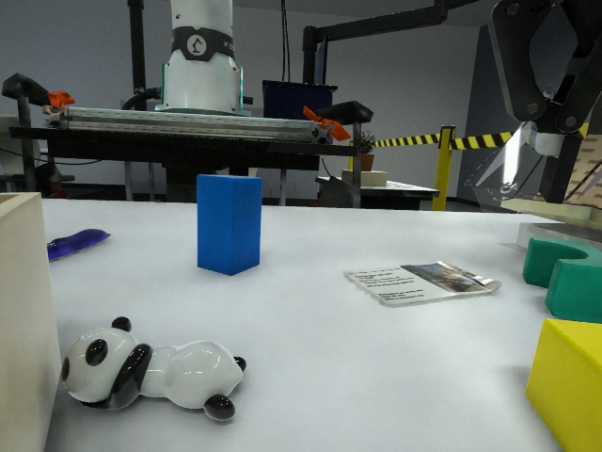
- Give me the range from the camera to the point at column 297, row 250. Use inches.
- about 11.0 inches
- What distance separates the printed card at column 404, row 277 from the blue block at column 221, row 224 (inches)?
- about 4.8 inches
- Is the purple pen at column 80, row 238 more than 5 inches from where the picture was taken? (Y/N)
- Y
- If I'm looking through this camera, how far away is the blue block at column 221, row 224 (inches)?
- about 8.2 inches
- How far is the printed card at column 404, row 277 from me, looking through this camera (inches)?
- about 8.6 inches
